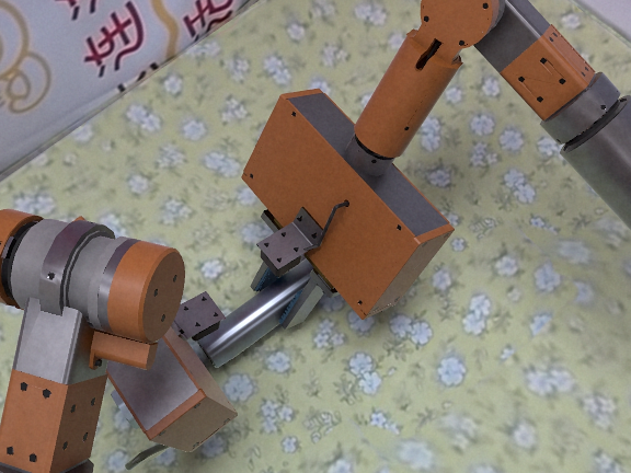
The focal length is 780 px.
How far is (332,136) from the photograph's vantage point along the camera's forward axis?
1.867ft

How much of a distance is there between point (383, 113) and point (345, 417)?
265 millimetres

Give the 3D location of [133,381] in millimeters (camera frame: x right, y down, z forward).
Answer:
(-114, 91, 485)

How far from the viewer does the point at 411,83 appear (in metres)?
0.502

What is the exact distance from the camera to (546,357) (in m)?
0.663

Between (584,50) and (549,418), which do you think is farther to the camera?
(584,50)

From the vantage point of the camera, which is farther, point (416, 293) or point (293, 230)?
point (416, 293)

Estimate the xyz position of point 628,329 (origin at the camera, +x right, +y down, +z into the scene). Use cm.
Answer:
(26.8, 7.9, 67.1)

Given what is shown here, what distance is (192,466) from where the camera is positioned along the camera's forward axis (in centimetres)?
63.3

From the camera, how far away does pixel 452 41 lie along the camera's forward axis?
0.489 m

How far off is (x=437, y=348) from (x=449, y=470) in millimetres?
101

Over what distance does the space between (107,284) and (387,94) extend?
0.249 m

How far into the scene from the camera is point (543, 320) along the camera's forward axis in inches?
26.63

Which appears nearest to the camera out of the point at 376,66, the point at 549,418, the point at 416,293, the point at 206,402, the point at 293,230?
the point at 206,402

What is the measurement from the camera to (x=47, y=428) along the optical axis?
1.159 feet

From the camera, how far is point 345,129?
58.3cm

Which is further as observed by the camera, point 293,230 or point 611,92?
point 293,230

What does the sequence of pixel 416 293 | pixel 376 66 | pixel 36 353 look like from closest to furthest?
pixel 36 353
pixel 416 293
pixel 376 66

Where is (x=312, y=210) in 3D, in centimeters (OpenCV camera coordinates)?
(-0.2, -1.9, 58.5)

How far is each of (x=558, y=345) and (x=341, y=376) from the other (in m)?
0.187

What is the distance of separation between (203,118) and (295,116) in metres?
0.222

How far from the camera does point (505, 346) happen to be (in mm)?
668

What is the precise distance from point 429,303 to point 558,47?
26.3 cm
